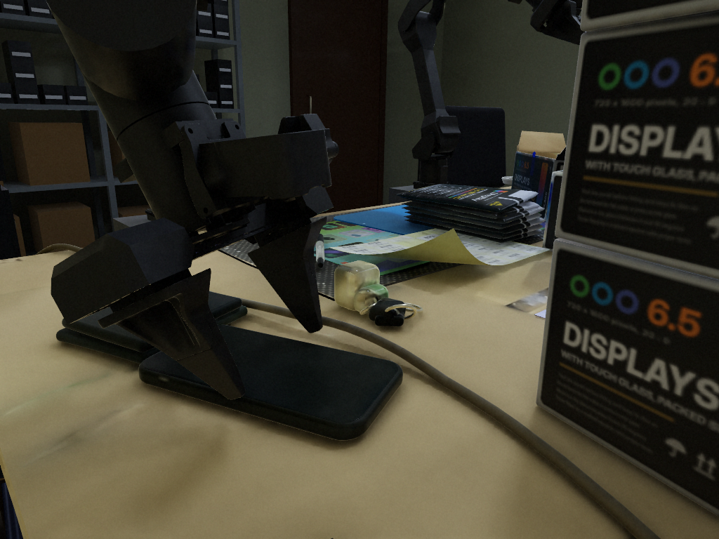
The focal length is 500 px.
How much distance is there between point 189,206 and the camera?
27.2cm

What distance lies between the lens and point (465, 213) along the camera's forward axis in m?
0.671

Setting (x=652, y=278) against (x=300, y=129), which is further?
(x=300, y=129)

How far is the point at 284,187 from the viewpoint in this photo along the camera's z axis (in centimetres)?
24.7

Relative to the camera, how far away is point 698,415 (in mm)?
213

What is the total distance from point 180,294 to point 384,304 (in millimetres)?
206

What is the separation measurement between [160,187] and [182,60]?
0.241ft

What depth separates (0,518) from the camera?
35.53 inches

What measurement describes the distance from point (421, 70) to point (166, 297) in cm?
103.4

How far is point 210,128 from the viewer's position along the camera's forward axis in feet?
0.926

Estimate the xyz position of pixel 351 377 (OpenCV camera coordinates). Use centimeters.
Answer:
(-0.5, 6.5, 30.2)

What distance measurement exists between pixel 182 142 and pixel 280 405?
0.150 m

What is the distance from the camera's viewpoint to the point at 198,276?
0.238m

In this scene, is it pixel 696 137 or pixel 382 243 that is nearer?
pixel 696 137

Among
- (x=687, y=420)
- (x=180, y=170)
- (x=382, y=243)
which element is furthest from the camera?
(x=382, y=243)

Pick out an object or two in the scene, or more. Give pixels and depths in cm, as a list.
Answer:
- stacked black packages (531,211): 66.6 cm
- barcode label sheet (496,252): 61.1 cm

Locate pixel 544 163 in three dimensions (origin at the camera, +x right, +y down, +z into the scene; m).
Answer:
(0.299, -0.172, 0.809)

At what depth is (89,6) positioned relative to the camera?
19.1cm
